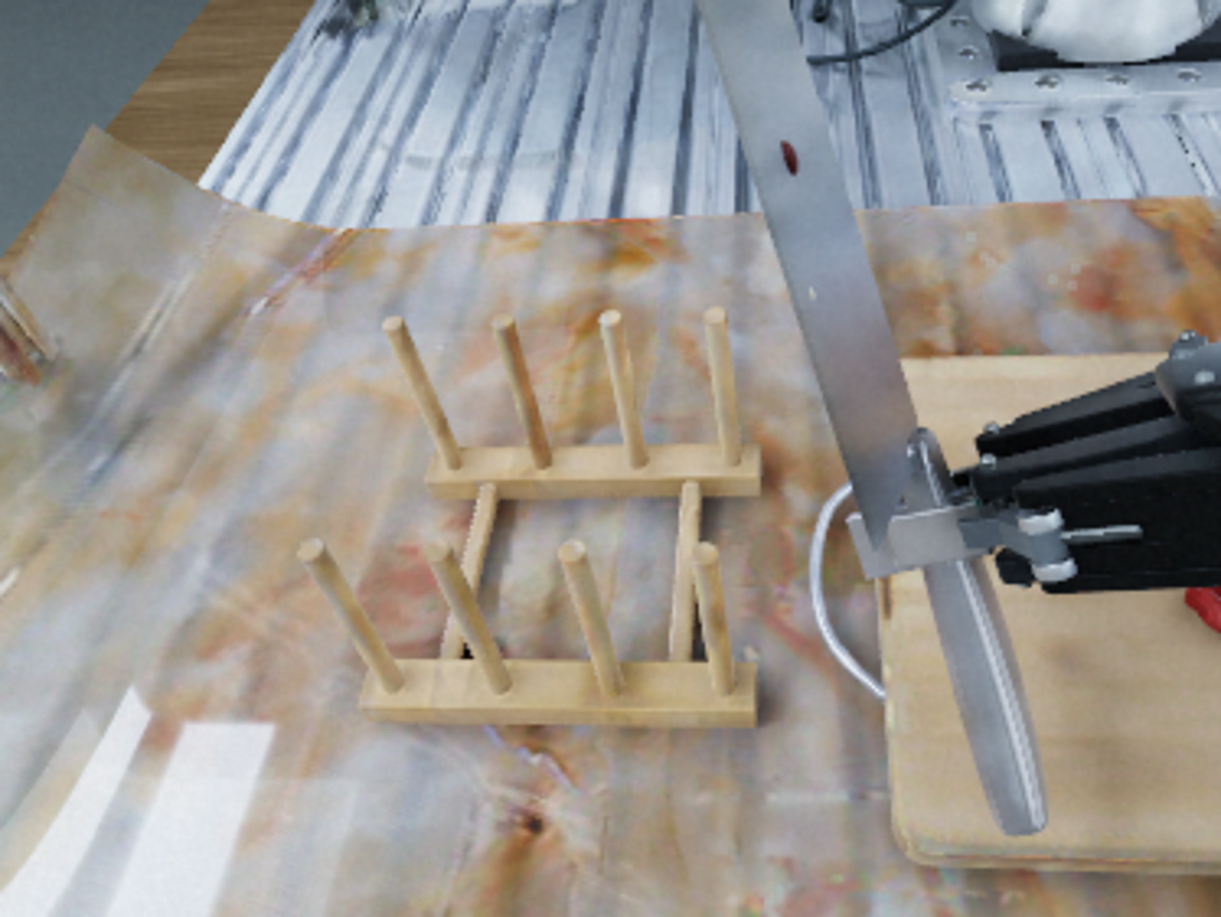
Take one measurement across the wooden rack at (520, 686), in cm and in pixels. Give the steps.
Real span ≈ 14.7 cm
Edge pixels: (528, 365), (528, 723)
Span in pixels = 723 - 365 = 358 px
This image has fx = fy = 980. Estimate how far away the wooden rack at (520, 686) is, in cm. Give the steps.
Depth = focal length · real span / span in pixels = 980 · 14.7 / 358 = 40.2 cm
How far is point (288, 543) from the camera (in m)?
0.465
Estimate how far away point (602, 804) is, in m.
0.370
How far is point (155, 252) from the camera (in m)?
0.562
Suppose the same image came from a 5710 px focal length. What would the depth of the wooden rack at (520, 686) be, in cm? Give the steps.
Depth = focal length · real span / span in pixels = 5710 · 14.7 / 358 = 234.5 cm
